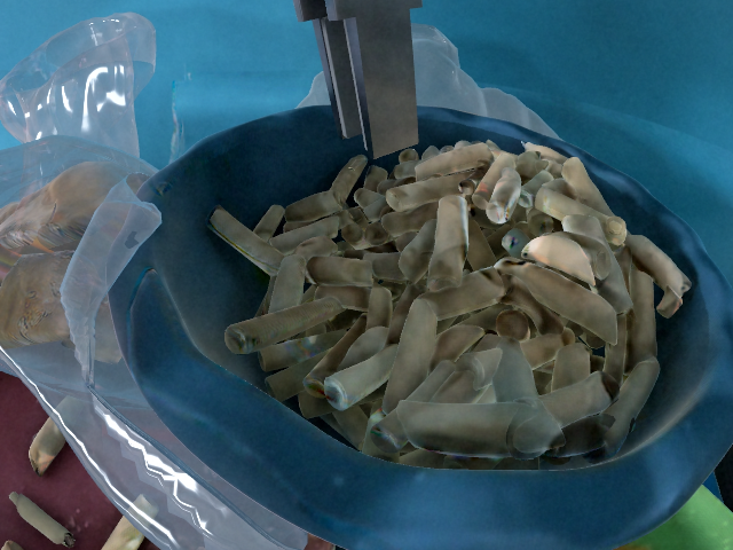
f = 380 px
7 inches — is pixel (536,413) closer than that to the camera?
Yes.
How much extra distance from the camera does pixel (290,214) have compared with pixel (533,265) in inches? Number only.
3.2
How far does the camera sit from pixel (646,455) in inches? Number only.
2.0
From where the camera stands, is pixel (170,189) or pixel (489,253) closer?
pixel (170,189)
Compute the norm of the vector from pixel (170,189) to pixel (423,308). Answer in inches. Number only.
3.9
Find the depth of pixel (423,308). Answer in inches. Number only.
4.7
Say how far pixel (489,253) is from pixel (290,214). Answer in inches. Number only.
4.1
